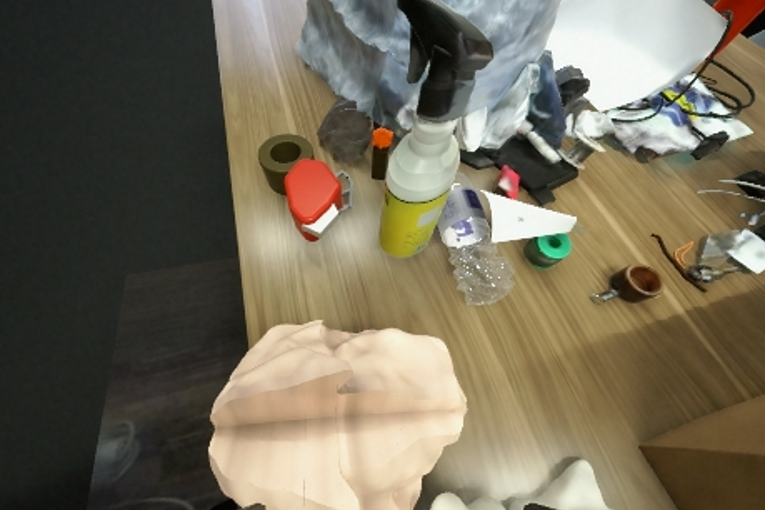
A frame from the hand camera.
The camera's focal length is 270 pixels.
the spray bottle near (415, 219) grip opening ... 2.7 inches
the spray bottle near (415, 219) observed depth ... 11.8 inches
